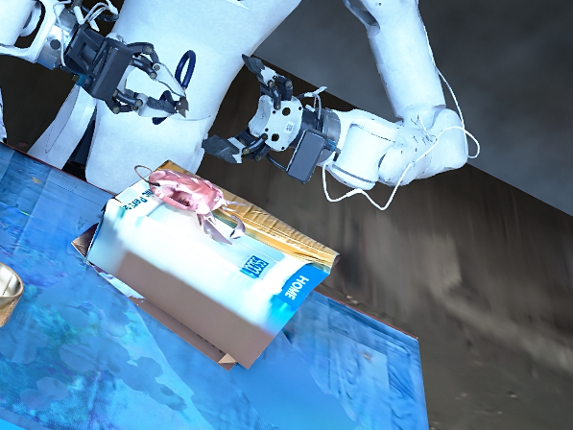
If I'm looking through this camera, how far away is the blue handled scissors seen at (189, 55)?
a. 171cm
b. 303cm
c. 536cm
a
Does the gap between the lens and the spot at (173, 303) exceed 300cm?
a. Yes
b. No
b
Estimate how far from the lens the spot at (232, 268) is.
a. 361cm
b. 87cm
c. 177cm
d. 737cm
c
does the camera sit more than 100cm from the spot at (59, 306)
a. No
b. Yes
b
